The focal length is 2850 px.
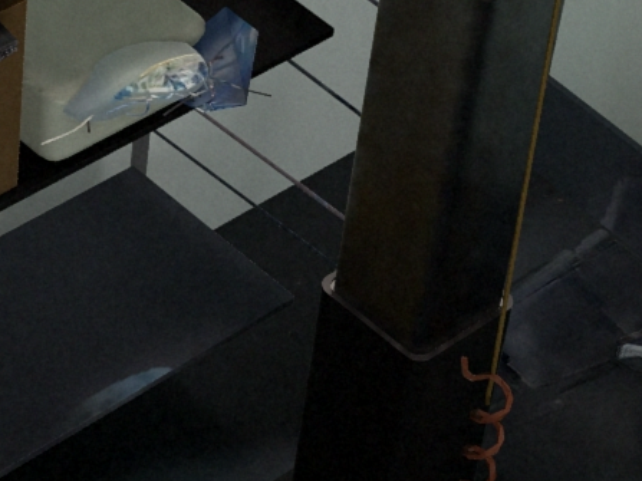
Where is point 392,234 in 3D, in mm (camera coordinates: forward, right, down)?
(2626, 66, -5)

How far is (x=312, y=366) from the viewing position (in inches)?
110.29

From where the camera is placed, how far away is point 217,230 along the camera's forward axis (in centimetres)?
395.9

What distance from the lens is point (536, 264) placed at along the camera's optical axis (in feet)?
13.061

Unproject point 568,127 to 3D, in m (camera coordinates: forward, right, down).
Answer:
(4.030, 0.349, -0.160)

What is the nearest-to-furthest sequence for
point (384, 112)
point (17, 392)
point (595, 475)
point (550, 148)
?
point (384, 112)
point (17, 392)
point (595, 475)
point (550, 148)

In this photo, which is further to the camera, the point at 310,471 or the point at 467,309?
the point at 310,471

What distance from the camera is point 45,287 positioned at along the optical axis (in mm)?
3424

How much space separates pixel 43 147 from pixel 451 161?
0.582 metres

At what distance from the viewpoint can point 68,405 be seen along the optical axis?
328.8 cm

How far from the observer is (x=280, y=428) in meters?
3.698

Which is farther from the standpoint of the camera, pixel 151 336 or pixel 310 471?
pixel 151 336

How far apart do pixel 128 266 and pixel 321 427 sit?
2.270 feet

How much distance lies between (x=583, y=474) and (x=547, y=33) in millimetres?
1300

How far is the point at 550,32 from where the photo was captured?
8.064 feet

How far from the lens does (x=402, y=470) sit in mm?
2778

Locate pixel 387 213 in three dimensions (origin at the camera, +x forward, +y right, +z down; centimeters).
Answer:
(261.9, 6.1, -2.5)

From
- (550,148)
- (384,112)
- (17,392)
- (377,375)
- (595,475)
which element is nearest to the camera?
(384,112)

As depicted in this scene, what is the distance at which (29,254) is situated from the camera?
3.463 meters

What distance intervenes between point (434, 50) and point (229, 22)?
0.584 m

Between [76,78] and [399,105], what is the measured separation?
0.495m

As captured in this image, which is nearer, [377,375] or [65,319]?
[377,375]

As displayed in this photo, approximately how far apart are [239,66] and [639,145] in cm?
108.1
